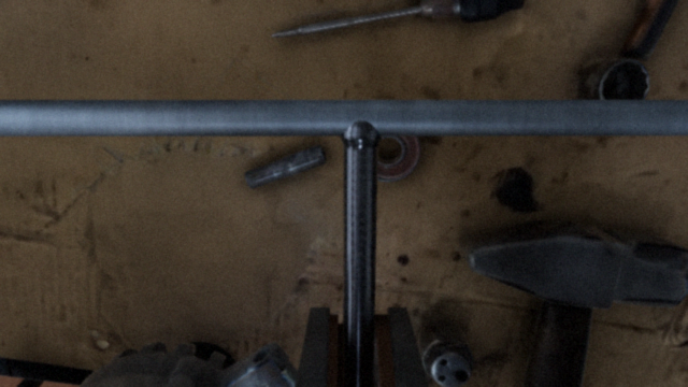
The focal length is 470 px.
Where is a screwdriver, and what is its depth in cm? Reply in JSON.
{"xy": [472, 9], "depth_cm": 25.6}
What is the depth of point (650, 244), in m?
0.28
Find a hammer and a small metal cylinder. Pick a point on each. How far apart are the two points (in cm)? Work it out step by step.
Hammer: at (631, 274), depth ≈ 27.4 cm
Small metal cylinder: at (298, 158), depth ≈ 29.1 cm
Difference across the image ≈ 20.9 cm
Depth difference = 29.1 - 27.4 = 1.7 cm
Total distance = √(difference across the image² + depth difference²) = √(20.9² + 1.7²) = 21.0 cm
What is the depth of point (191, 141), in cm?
30.3
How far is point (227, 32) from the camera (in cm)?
28.2
